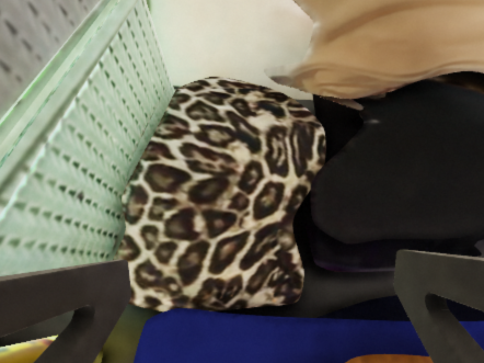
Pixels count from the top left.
How far must I push the gripper forward so the fingertips line up with the leopard print fabric at pixel (177, 242), in cm? -> 8.8
How far must I push the gripper forward so the fingertips line up with the spot at pixel (96, 210), in cm? -> 9.2
The gripper needs to line up with the leopard print fabric at pixel (177, 242); what side-to-side move does that take, in cm? Use signs: + is right. -> -6.8
is the spot at pixel (96, 210) more right than the gripper fingers -> Nope.
